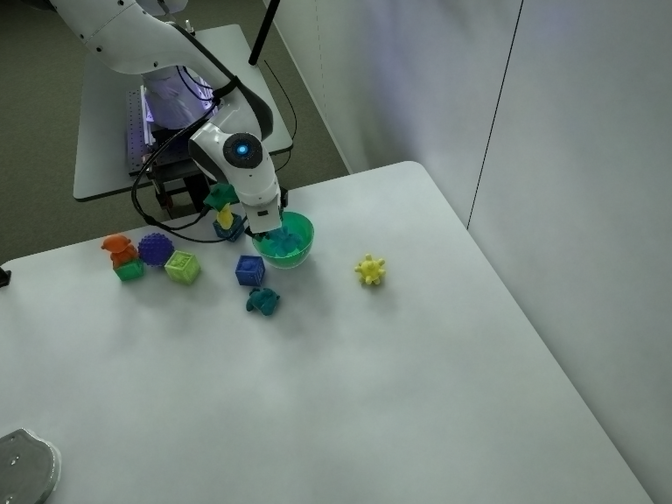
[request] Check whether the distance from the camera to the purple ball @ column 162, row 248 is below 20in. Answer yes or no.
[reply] no
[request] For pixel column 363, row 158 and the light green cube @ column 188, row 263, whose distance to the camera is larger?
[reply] Pixel column 363, row 158 is the more distant one.
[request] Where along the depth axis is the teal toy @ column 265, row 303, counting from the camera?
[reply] I'd say 39.2in.
